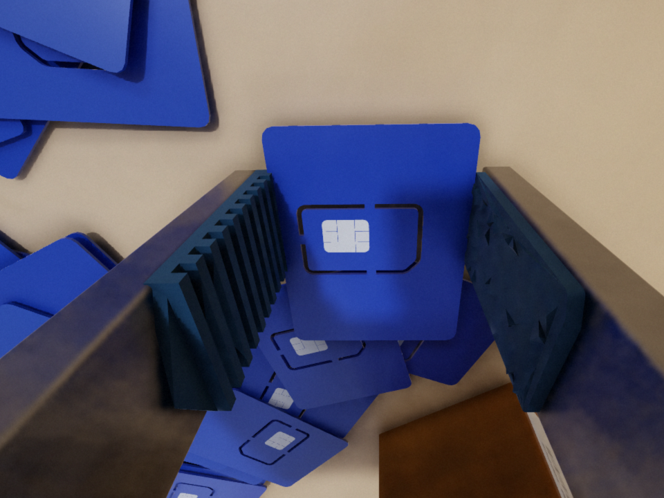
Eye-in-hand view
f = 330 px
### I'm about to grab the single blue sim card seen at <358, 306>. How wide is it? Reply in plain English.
Around 4.2 centimetres, I'd say.

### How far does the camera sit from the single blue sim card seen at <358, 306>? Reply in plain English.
Close to 8.5 centimetres.

